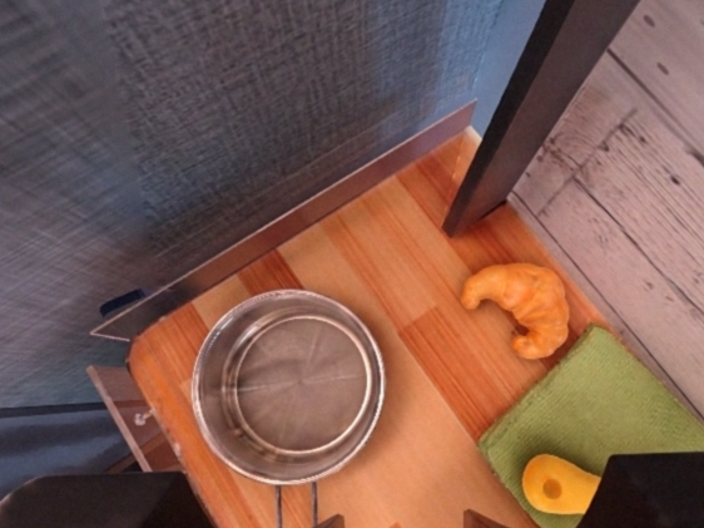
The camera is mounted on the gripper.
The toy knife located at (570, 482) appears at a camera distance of 18.3 cm.
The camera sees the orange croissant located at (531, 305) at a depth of 21.4 cm.
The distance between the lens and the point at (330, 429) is 22.4 cm.
